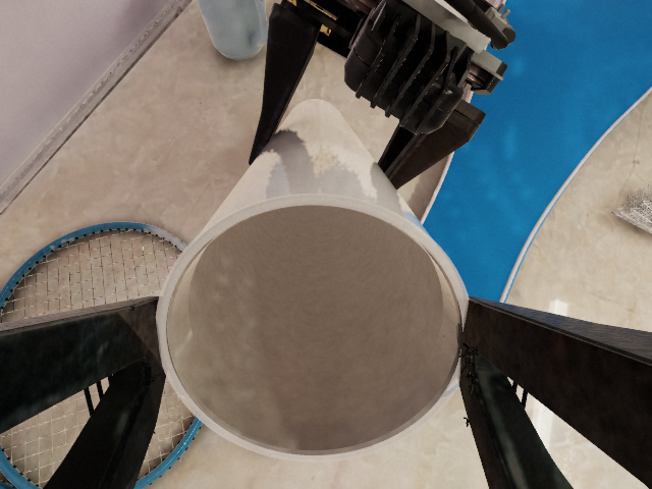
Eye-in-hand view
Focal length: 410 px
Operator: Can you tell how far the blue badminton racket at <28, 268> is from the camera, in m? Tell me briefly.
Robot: It's about 0.389m away.
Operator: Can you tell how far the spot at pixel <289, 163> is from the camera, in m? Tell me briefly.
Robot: It's about 0.106m away.
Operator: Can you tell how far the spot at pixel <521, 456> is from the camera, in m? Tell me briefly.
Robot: It's about 0.069m away.
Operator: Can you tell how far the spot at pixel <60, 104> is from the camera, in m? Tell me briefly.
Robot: It's about 0.500m away.
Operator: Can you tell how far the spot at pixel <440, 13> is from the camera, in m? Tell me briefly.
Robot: It's about 0.123m away.
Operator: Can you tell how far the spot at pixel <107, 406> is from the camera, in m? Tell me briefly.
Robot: It's about 0.075m away.
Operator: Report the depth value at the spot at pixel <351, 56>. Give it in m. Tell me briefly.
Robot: About 0.121m.
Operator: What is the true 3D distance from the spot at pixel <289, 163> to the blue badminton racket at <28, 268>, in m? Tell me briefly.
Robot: Just about 0.396m.
